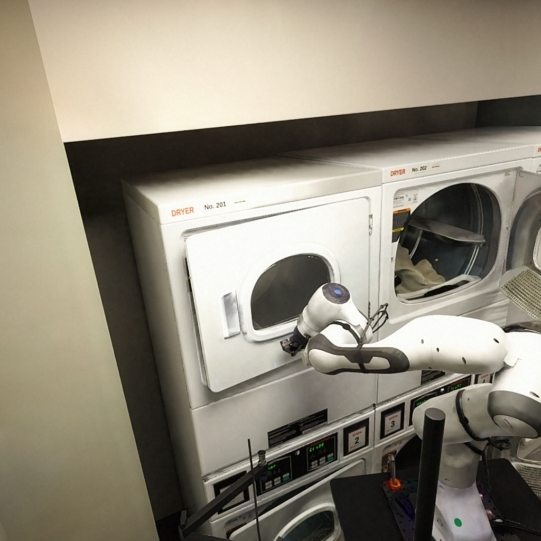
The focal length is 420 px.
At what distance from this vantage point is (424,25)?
1.170 metres

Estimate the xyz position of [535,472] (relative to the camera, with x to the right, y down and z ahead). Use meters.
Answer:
(1.227, 0.932, 1.950)

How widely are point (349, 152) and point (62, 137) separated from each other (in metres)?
1.112

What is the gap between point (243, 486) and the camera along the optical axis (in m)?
0.968

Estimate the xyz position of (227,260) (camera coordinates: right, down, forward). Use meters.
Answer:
(-0.111, -0.027, 1.086)

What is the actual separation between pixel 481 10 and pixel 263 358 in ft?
3.952

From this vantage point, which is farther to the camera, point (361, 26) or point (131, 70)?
point (361, 26)

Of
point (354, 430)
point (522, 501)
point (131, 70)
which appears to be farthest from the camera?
point (354, 430)

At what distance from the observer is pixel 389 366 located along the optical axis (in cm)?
85.5

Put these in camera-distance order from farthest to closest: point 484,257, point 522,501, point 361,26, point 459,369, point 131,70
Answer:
point 484,257, point 522,501, point 361,26, point 131,70, point 459,369

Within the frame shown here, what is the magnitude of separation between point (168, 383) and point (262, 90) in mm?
1136

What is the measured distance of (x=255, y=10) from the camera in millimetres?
968

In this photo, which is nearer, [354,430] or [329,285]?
[329,285]

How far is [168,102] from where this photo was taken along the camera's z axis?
95.0cm

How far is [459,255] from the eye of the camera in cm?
188.4

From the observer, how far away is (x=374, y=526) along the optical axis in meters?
1.200

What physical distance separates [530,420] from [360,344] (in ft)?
1.072

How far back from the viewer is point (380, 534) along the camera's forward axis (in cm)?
117.7

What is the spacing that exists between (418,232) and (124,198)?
1.391 meters

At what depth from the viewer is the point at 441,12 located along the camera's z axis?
3.876 ft

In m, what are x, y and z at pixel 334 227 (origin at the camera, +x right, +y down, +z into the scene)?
(0.187, -0.125, 1.241)

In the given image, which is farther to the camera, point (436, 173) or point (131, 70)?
point (436, 173)

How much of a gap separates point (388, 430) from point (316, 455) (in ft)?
1.103
